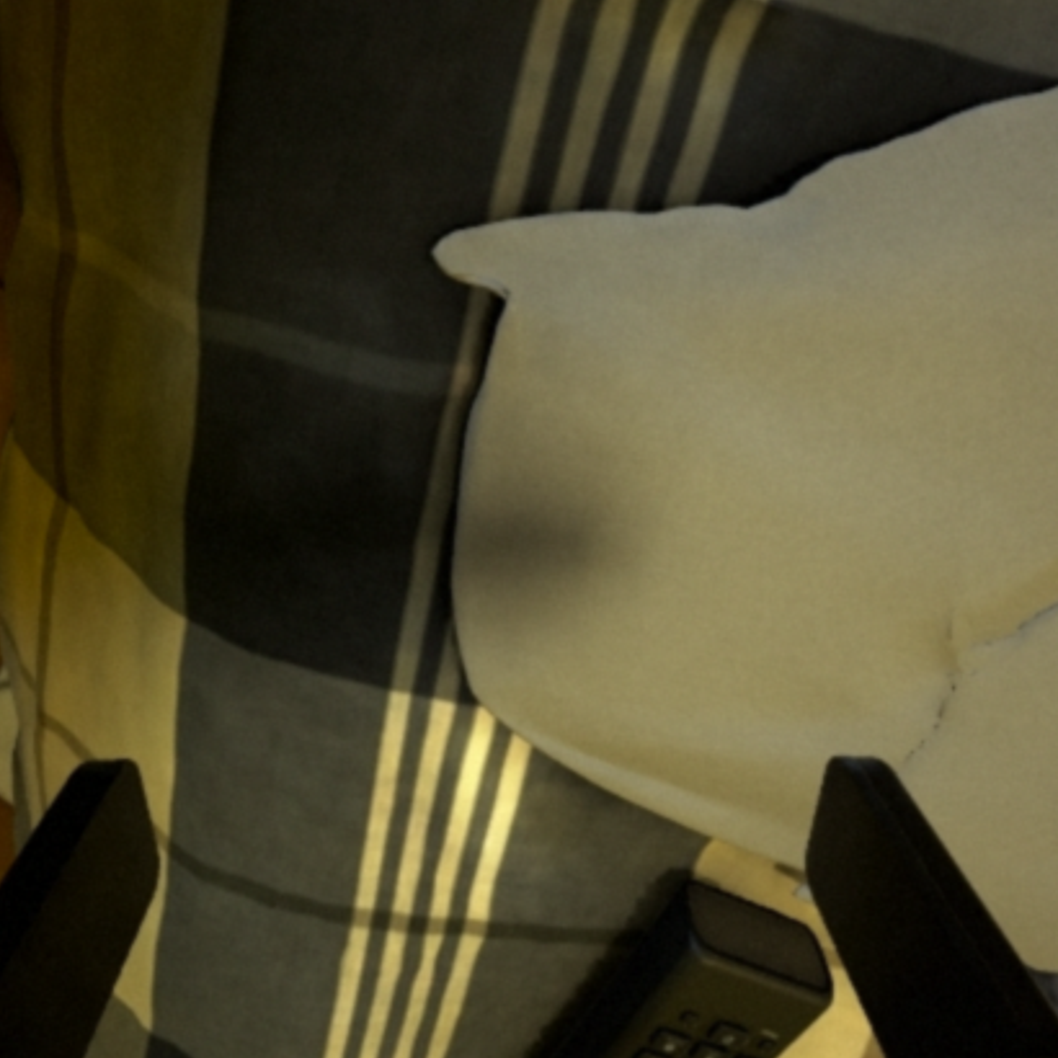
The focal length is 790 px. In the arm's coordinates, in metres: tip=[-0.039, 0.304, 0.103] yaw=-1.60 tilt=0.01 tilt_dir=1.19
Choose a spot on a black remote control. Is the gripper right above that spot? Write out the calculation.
Black remote control: pixel (695, 958)
Spot straight below the gripper: (482, 540)
Error right in the image ≈ 0.057 m
Error up in the image ≈ -0.115 m
Image right, in the arm's axes = (cos(yaw), sin(yaw)) = (cos(-1.60), sin(-1.60)) = (-0.029, -1.000)
Image up, in the arm's axes = (-sin(yaw), cos(yaw)) = (1.000, -0.029)
Move = error right × image right + error up × image up = 0.057 × (-0.029, -1.000) + (-0.115) × (1.000, -0.029) = (-0.117, -0.054) m
Goal = tip + move = (-0.039, 0.304) + (-0.117, -0.054) = (-0.156, 0.250) m
Distance to move = √((-0.117)² + (-0.054)²) = 0.129 m
Lined up (within 0.02 m)? 0.129 ≥ 0.02, so no
